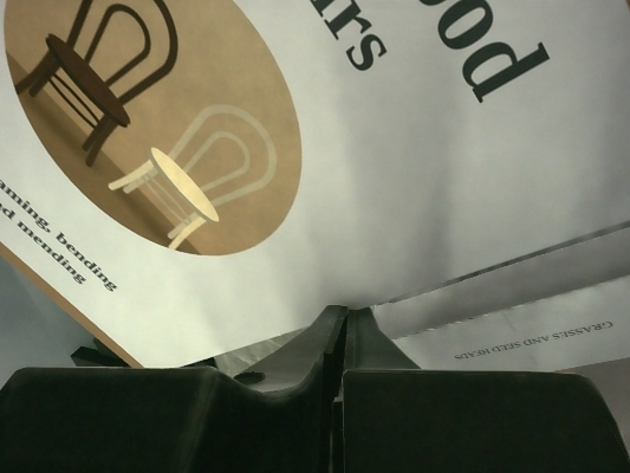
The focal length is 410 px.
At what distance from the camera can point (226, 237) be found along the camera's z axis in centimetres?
12.6

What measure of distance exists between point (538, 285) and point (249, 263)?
113 mm

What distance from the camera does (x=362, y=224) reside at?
10.7 cm

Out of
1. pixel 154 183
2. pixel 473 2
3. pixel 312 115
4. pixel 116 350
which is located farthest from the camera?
pixel 116 350

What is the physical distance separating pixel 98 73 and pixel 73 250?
3.02 inches

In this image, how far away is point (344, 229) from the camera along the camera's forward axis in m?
0.110

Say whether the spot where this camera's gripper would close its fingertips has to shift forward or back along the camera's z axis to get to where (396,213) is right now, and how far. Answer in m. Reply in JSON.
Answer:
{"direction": "back", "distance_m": 0.040}

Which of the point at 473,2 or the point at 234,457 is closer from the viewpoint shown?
the point at 234,457

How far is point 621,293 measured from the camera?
0.430 feet

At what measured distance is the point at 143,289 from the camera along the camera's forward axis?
6.20 inches

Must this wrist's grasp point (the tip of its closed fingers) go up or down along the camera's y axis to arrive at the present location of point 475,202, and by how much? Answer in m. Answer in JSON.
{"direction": "up", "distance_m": 0.026}

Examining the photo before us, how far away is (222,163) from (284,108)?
0.025m

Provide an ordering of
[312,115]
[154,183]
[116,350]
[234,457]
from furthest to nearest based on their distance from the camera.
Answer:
[116,350] → [154,183] → [312,115] → [234,457]

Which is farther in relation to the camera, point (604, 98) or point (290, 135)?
point (290, 135)

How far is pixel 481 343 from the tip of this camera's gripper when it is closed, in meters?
0.063

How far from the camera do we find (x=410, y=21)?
77mm

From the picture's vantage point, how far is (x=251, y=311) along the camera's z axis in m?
0.143

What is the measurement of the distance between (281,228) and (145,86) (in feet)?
0.164

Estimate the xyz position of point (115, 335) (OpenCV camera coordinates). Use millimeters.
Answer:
(-88, 44, 185)

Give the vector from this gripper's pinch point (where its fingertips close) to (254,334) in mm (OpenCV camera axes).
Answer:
(-34, 17, 8)

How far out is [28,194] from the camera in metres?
0.146

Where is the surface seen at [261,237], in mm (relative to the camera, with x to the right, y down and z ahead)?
(-16, 0, 121)

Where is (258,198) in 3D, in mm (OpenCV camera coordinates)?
(-16, -11, 113)

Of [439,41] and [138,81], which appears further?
[138,81]

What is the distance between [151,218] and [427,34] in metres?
0.097

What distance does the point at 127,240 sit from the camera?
0.471ft

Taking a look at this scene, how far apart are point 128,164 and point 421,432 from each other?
11.7cm
